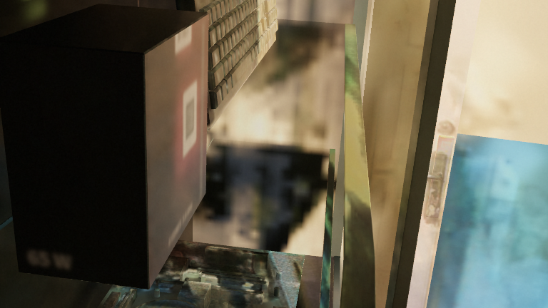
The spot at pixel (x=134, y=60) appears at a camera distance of 29.7 cm.
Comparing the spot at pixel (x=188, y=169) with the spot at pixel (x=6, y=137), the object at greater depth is the spot at pixel (x=188, y=169).
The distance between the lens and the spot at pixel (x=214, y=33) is 57.8 cm.
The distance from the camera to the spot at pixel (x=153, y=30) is 34.7 cm.
